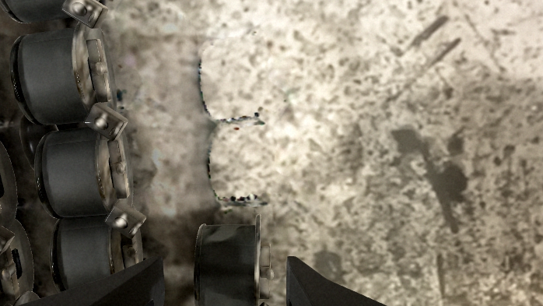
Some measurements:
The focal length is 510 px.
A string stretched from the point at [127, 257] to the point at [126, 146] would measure 3.9 centimeters.
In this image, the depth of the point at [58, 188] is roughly 15.7 centimeters.
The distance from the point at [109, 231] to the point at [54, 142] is 3.3 centimeters.
